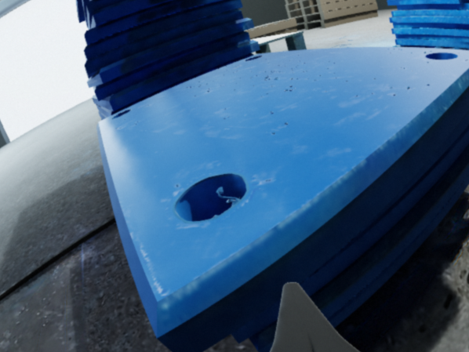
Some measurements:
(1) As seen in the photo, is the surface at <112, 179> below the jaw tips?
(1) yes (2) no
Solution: 2
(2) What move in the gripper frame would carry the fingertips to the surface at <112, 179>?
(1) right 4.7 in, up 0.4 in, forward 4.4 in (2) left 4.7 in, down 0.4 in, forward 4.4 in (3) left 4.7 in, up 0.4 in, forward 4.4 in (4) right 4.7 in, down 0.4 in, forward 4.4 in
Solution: 2
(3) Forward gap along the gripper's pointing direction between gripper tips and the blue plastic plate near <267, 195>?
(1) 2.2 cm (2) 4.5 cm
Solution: 2
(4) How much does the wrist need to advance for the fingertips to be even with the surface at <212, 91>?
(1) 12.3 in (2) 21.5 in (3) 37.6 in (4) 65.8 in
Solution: 1
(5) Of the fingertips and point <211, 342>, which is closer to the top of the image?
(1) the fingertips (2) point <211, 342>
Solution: 1
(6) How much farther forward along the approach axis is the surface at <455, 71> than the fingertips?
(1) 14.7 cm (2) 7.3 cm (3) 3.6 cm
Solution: 1
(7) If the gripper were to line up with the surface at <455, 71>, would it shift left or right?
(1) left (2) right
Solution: 2
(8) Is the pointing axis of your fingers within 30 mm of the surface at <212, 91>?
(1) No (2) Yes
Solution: 1
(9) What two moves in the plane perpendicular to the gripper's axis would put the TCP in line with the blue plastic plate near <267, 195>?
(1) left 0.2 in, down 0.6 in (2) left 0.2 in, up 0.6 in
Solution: 2
